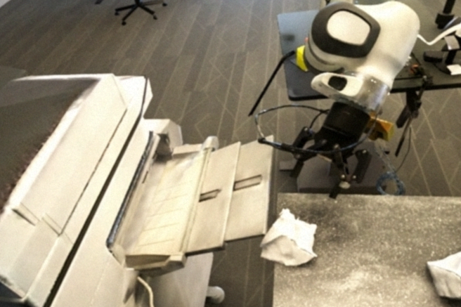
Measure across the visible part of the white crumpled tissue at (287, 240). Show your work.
Real span ≈ 10.2 cm
Edge pixels: (269, 230), (315, 256)
Apparent span = √((315 − 269)² + (256 − 230)²) = 53 px
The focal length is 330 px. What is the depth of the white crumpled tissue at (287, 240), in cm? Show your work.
Depth = focal length × real span ÷ apparent span = 330 × 10.2 ÷ 53 = 63.5 cm
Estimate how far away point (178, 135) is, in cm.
102.5
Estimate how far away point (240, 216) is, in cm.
69.9
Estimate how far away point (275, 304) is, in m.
0.61
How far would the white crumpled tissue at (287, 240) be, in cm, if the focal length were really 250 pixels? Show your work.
Depth = focal length × real span ÷ apparent span = 250 × 10.2 ÷ 53 = 48.1 cm
